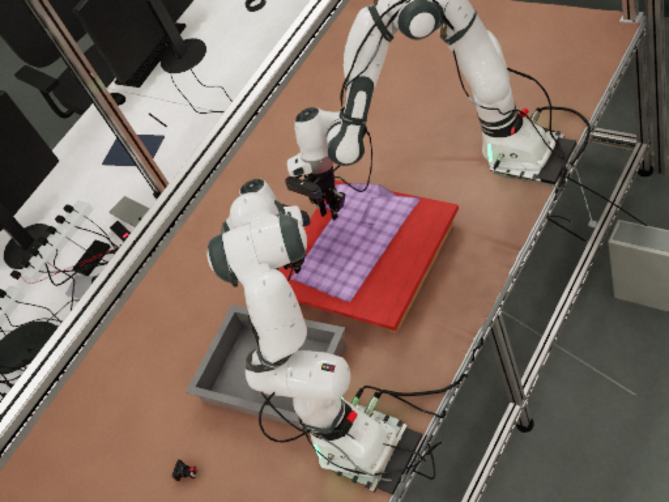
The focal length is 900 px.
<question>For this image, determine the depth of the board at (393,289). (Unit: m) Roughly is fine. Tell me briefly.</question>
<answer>The scene depth at the board at (393,289) is 2.5m.</answer>
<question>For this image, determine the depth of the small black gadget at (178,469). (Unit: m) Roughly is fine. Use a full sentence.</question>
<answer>The scene depth at the small black gadget at (178,469) is 2.4m.</answer>
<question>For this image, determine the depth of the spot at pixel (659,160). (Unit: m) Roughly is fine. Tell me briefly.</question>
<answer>The scene depth at the spot at pixel (659,160) is 3.4m.</answer>
